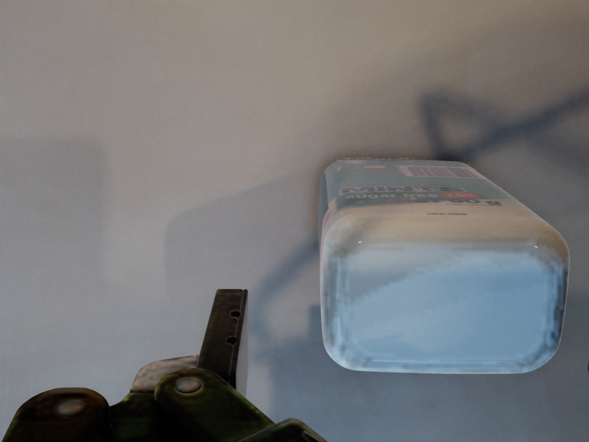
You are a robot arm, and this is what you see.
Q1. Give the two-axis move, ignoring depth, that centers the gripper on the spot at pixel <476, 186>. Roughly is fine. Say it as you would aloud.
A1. one inch right / one inch up

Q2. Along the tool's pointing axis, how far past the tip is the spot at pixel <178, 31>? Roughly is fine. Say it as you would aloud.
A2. four inches

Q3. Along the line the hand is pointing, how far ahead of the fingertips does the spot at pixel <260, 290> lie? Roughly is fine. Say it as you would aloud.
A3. three inches

